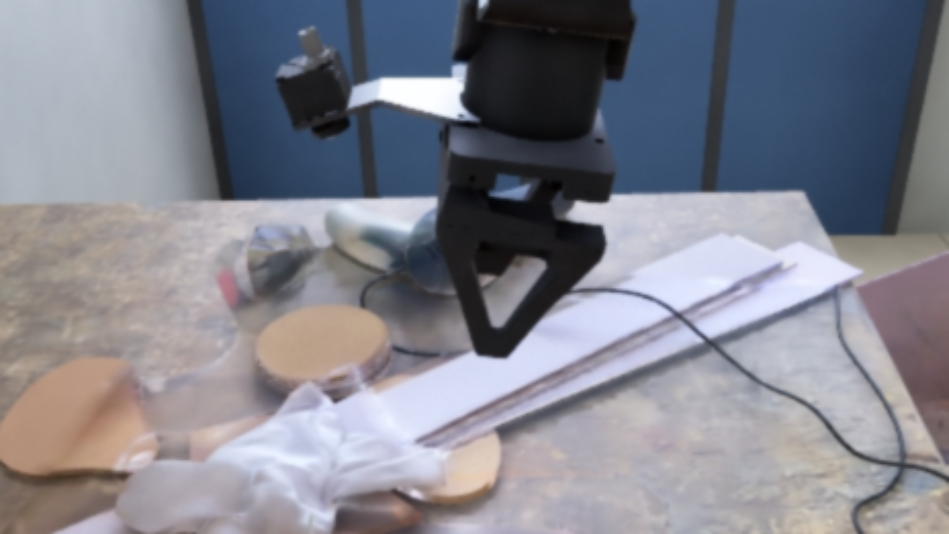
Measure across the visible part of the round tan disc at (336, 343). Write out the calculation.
Physical size ≈ 9.4 cm
Edges: (256, 343), (388, 343)
Size in the image = 388 - 256 = 132 px
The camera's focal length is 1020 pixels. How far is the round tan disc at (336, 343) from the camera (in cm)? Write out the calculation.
Depth = focal length × physical size / size in the image = 1020 × 9.4 / 132 = 72.6 cm
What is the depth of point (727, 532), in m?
0.56
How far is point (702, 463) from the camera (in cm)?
61.3
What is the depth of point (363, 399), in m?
0.66
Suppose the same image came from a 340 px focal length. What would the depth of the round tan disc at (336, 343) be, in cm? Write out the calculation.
Depth = focal length × physical size / size in the image = 340 × 9.4 / 132 = 24.2 cm
